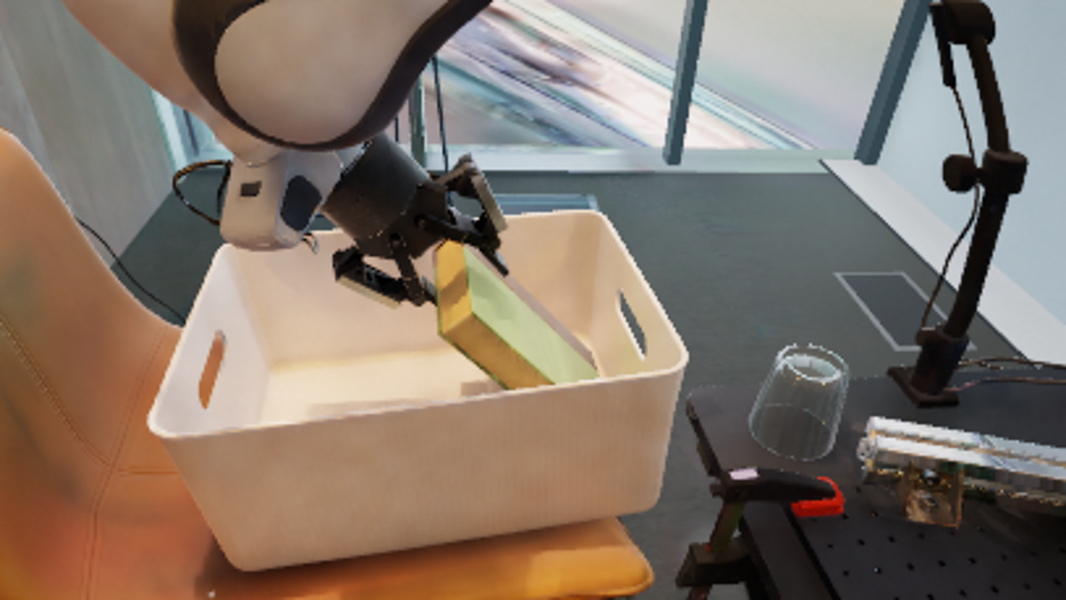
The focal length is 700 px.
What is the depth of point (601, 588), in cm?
54.1
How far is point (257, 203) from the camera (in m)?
0.43
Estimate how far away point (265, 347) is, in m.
0.75
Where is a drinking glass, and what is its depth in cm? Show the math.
Location: (797, 386)
Edges: (783, 455), (819, 346)
Apparent size = √((819 - 783)² + (455 - 346)²) = 115 px
Actual size ≈ 10.1 cm
Distance from the camera = focal length × actual size / apparent size = 700 × 10.1 / 115 = 61.5 cm
